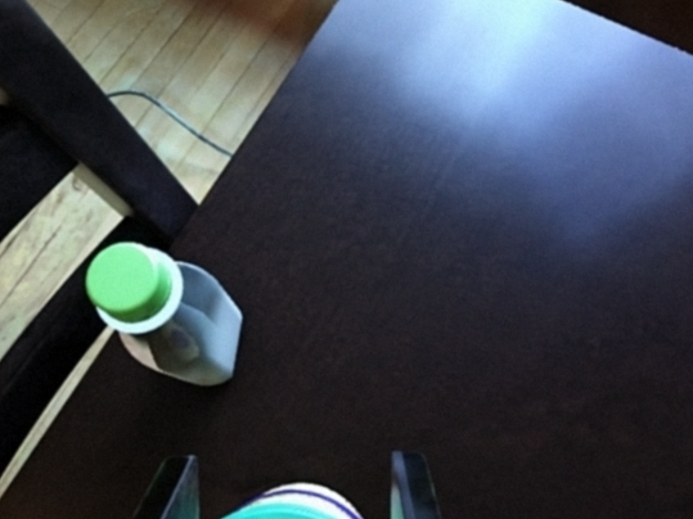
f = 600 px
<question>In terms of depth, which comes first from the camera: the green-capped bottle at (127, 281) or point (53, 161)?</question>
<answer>the green-capped bottle at (127, 281)</answer>
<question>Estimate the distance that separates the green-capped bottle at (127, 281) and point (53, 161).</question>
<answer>145 mm</answer>
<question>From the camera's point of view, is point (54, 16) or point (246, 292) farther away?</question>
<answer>point (54, 16)</answer>
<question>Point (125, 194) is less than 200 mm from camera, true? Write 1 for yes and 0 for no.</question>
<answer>0</answer>
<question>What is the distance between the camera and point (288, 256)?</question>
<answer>376 mm</answer>
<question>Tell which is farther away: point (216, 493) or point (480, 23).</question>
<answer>point (480, 23)</answer>
